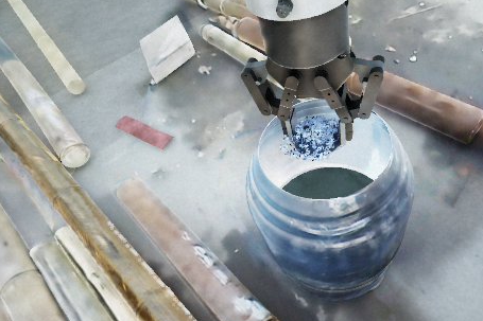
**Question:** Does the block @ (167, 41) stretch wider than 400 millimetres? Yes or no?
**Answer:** No.

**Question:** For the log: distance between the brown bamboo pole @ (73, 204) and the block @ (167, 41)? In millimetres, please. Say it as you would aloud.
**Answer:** Six hundred thirty-nine millimetres.

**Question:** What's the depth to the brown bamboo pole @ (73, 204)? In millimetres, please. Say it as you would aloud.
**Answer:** Eight hundred twenty-one millimetres.

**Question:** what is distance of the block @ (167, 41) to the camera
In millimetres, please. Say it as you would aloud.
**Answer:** One thousand one hundred ninety-three millimetres.

